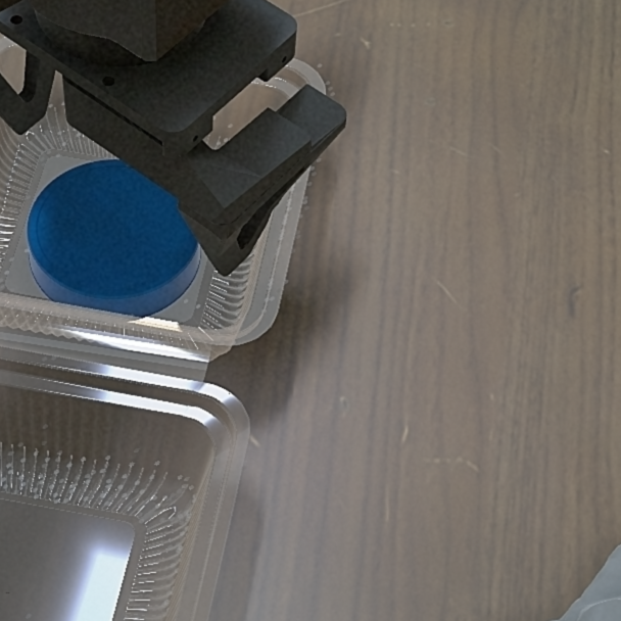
### How far from the point at (520,386) is the point at (375,478), in millimeters? Answer in JSON.
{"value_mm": 67}

### What is the Euclidean distance between the point at (88,294) and the point at (270,536), in millimeters? Answer in JSON.
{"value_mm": 109}

### How far does the camera sit from the point at (447,614), in millimeters? Answer in JSON.
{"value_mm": 570}

### Distance from camera to the point at (88,294): does it exceed 400 millimeters? Answer in JSON.
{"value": true}

### Distance between the point at (487,484) and the point at (447,614) please
Answer in millimeters. Answer in JSON.
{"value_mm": 52}

### Does the point at (409,616) fall at a range of less than 300 millimeters from the camera? Answer in JSON.
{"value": false}

### camera to the point at (375,478) distance pls
Answer in millimeters. Answer in JSON.
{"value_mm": 597}

### How far is the point at (520,386) from where the picture was taken, in millimeters? Answer in JSON.
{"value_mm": 622}

